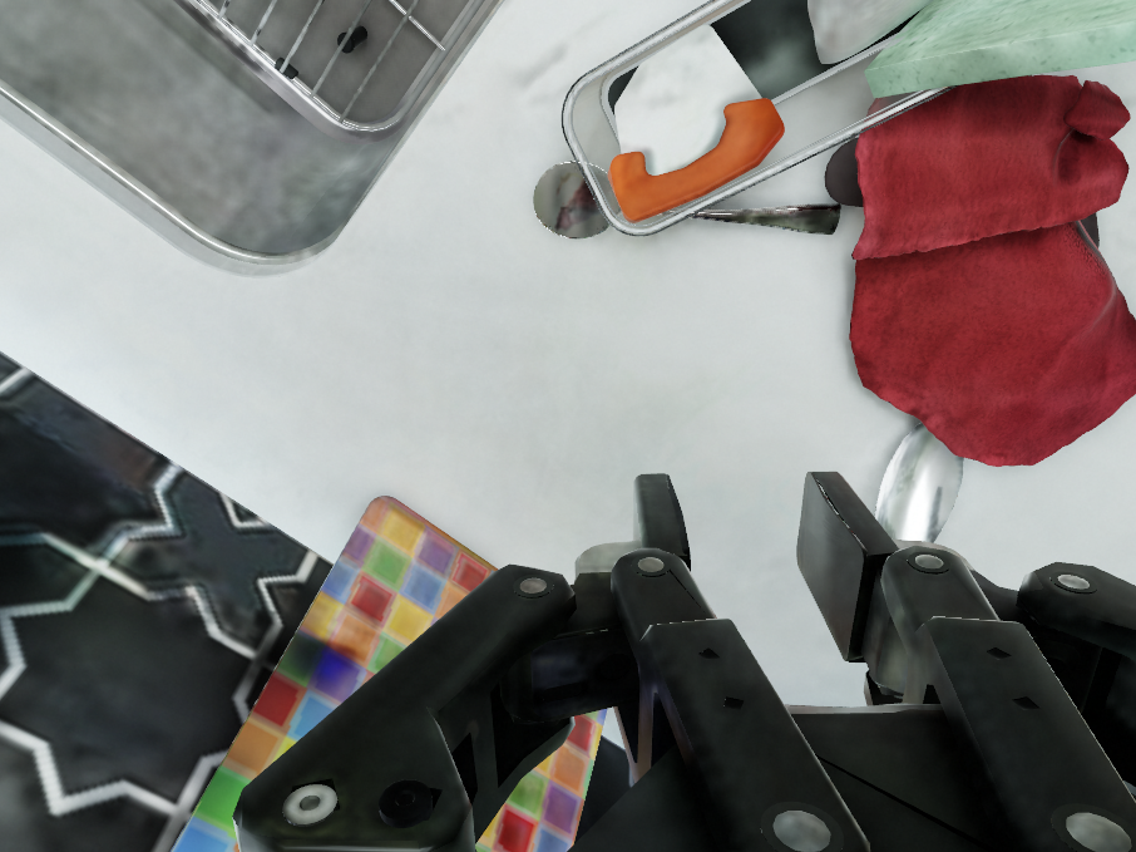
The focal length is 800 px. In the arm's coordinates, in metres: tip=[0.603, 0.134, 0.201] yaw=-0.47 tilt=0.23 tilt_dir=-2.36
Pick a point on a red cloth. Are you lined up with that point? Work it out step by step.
Red cloth: at (1008, 301)
Spot straight below the gripper: (686, 188)
Gap right in the picture: about 0.160 m
Gap up in the picture: about -0.057 m
Picture right, in the arm's axes = (cos(yaw), sin(yaw)) = (cos(-0.47), sin(-0.47)) = (0.892, -0.453)
Picture up, in the arm's axes = (-sin(yaw), cos(yaw)) = (0.453, 0.892)
Move = gap right * picture right + gap up * picture up = 0.160 * (0.892, -0.453) + (-0.057) * (0.453, 0.892) = (0.117, -0.123) m
Goal = tip + move = (0.603, 0.134) + (0.117, -0.123) = (0.720, 0.011) m
Distance to move = sqrt(0.117^2 + (-0.123)^2) = 0.170 m
Lined up (within 0.02 m)? 0.170 >= 0.02, so no
